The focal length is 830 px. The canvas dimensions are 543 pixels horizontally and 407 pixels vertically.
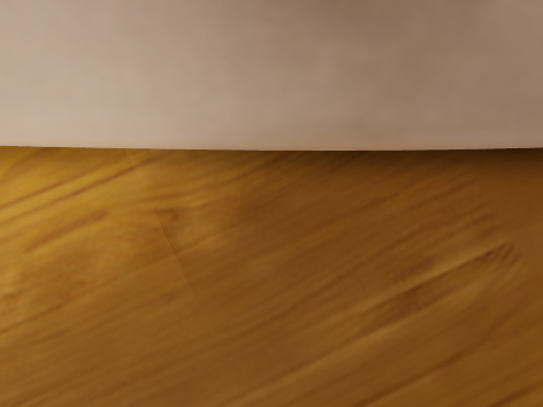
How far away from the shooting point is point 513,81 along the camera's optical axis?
0.502ft

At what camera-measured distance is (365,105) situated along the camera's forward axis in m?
0.17

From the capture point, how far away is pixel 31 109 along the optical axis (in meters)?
0.17

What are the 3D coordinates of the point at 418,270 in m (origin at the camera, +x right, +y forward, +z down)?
(0.034, 0.188, 0.016)

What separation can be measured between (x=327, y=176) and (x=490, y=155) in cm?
4.0

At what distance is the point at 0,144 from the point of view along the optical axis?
0.20 meters

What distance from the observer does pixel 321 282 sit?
0.620 ft

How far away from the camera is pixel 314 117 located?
6.77 inches

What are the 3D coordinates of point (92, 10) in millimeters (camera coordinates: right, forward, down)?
(-28, 135, -30)

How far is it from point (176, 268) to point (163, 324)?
1.4 centimetres

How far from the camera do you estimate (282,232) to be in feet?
0.64

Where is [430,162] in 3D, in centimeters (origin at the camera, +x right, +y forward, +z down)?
(3.8, 19.8, -1.0)

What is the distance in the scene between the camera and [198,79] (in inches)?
6.18

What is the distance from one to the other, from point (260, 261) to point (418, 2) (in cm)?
8.2

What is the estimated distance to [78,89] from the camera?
0.538 feet
